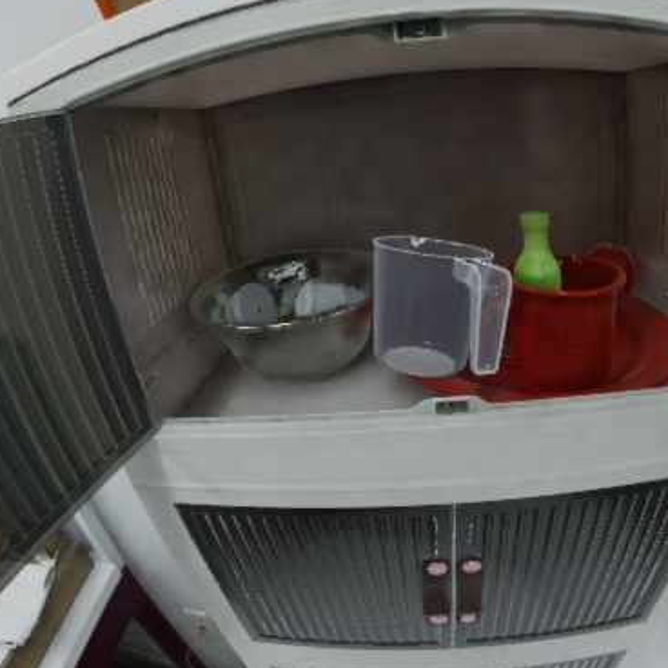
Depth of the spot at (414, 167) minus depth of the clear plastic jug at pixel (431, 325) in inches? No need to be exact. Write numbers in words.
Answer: Seven inches
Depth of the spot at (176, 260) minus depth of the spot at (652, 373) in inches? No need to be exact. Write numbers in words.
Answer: Six inches
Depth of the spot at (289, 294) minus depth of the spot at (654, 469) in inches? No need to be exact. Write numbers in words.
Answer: Ten inches
